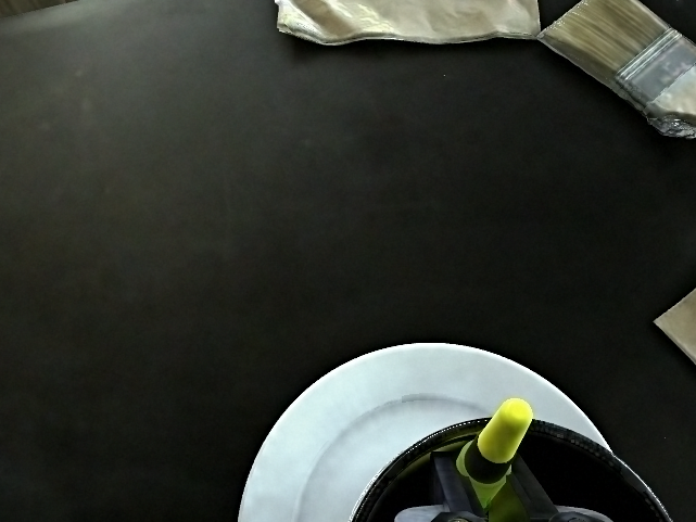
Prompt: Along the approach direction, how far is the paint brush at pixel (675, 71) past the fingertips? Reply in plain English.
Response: The forward distance from the fingertips along the gripper's pointing direction to the paint brush at pixel (675, 71) is 22.4 cm.

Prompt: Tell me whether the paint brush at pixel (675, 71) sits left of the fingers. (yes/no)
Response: no

